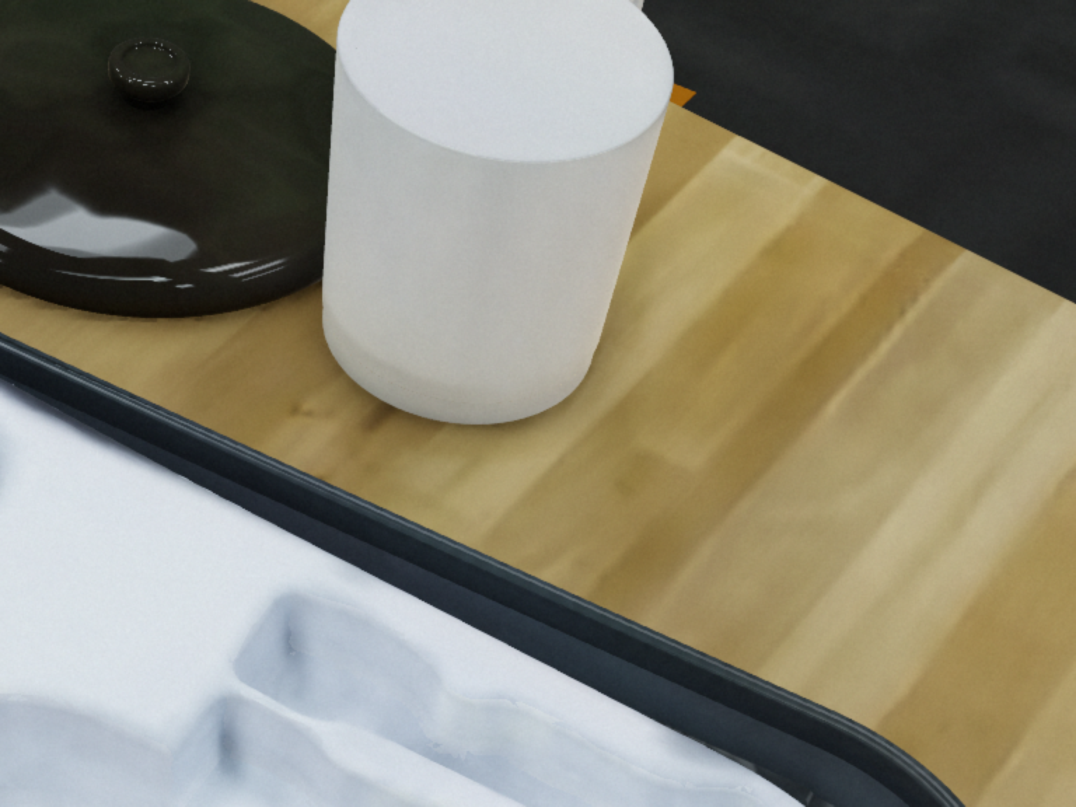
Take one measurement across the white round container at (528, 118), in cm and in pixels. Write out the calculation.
True span ≈ 6.8 cm
Opposite edges: (327, 199), (635, 217)
Apparent span = √((635 - 327)² + (217 - 199)²) = 309 px
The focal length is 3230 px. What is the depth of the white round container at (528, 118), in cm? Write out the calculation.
Distance from the camera = focal length × true span / apparent span = 3230 × 6.8 / 309 = 71.1 cm
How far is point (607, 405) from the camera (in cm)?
74.4
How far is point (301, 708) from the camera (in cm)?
47.0
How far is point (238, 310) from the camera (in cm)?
74.8
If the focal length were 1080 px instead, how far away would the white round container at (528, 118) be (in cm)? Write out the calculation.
Distance from the camera = focal length × true span / apparent span = 1080 × 6.8 / 309 = 23.8 cm
